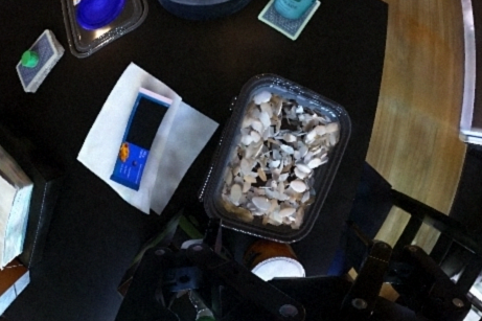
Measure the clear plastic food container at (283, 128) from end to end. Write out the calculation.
Actual size ≈ 18.8 cm
Edge pixels: (247, 234), (302, 85)
Apparent size = √((302 - 247)² + (234 - 85)²) = 159 px
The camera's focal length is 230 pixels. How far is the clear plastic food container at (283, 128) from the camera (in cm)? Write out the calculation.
Depth = focal length × actual size / apparent size = 230 × 18.8 / 159 = 27.2 cm
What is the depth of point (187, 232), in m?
0.268
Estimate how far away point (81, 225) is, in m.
0.312
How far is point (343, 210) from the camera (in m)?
0.365
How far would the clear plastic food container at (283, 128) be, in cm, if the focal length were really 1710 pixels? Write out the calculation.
Depth = focal length × actual size / apparent size = 1710 × 18.8 / 159 = 202.2 cm
